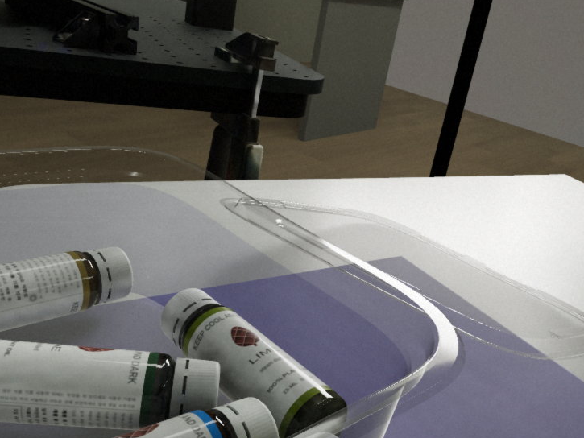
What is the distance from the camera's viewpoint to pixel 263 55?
58.0 centimetres

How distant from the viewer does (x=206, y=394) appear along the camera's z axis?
0.204 metres

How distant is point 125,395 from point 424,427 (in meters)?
0.108

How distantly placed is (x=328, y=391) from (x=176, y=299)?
72mm

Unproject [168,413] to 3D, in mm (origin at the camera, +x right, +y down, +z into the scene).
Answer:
(-37, 59, 205)

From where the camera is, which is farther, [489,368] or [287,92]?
[287,92]

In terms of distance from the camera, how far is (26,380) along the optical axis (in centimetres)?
19.7

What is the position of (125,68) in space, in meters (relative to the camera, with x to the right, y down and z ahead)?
(-0.137, -0.124, 0.561)

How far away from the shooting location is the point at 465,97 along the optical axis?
87.1 cm

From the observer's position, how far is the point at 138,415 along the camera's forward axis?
201mm

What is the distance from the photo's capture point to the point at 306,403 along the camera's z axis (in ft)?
0.662

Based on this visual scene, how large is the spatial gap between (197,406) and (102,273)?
81mm

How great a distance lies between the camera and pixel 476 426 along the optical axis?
24.6 centimetres

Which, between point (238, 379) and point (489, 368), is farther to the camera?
point (489, 368)

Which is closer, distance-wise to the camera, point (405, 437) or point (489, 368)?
point (405, 437)

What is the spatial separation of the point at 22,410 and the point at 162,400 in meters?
0.039

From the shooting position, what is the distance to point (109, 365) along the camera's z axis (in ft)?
0.666

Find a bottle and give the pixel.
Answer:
(140, 402)
